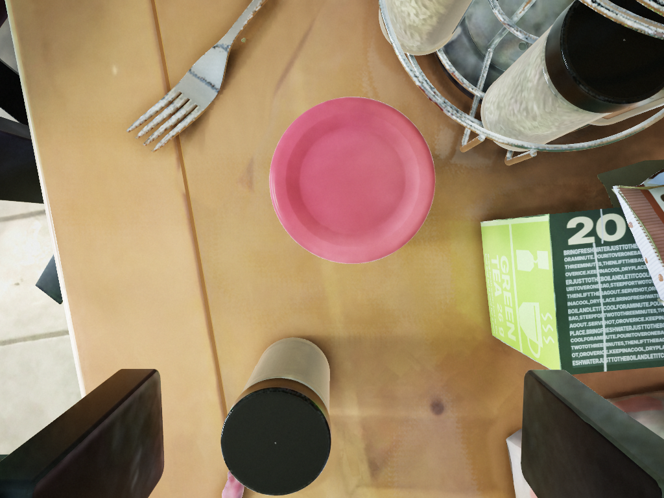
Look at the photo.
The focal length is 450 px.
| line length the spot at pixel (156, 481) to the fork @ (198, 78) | 23 cm |
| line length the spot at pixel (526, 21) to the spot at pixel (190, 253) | 23 cm |
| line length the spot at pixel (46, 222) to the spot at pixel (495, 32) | 122 cm |
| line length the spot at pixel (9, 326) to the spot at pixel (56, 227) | 114 cm |
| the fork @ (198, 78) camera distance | 26 cm |
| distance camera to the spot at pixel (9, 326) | 117 cm |
